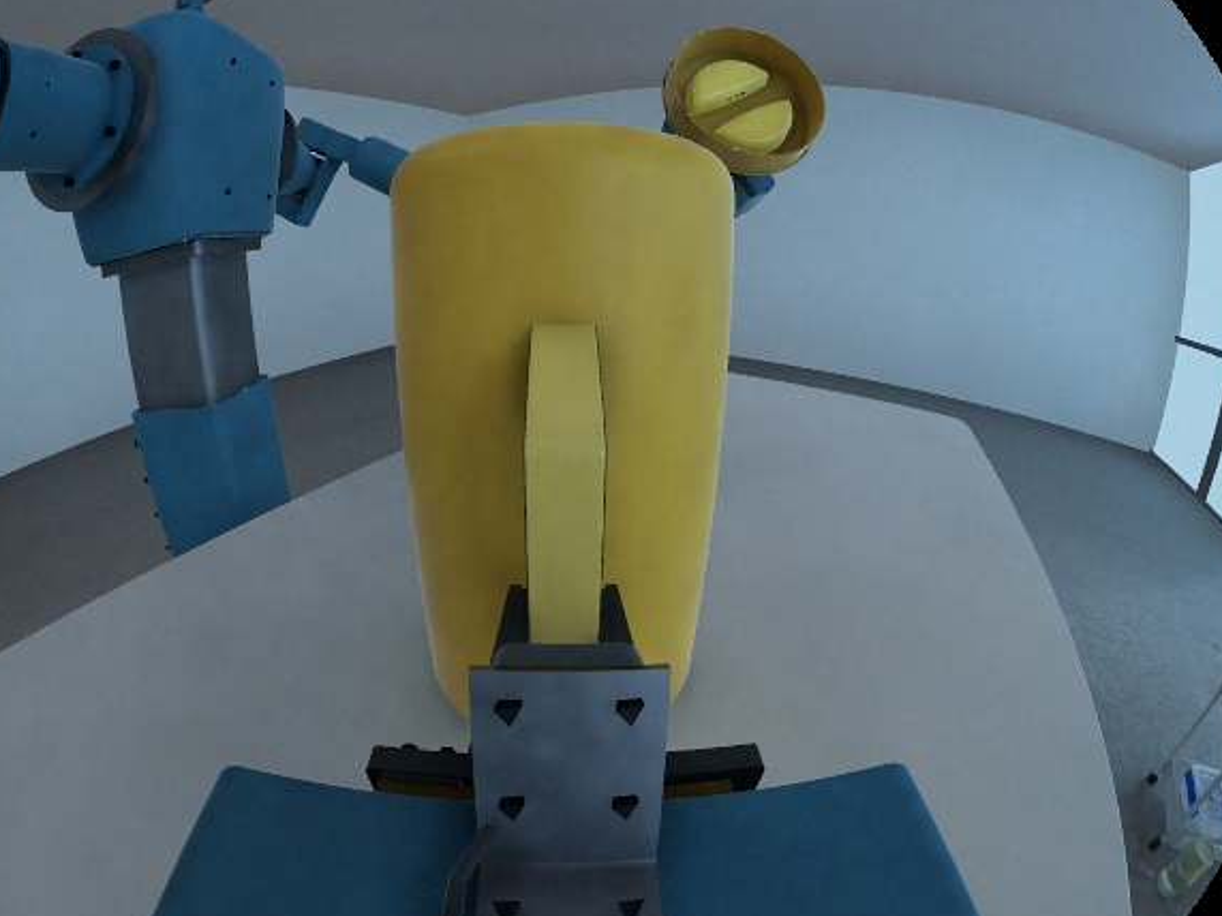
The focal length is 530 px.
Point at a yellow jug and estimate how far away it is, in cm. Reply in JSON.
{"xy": [585, 309], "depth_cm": 15.2}
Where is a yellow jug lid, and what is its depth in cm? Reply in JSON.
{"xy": [705, 65], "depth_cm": 38.6}
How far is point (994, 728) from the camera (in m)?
0.212
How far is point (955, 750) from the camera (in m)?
0.206
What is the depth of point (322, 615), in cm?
33.1
